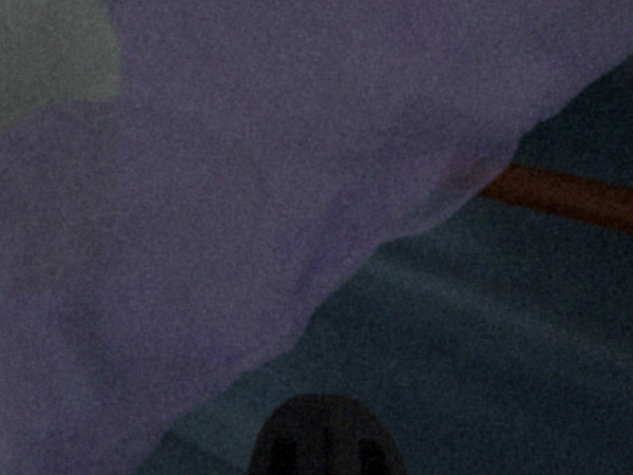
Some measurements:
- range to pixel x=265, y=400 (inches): 27.3
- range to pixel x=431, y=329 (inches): 24.4
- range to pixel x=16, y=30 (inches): 6.3
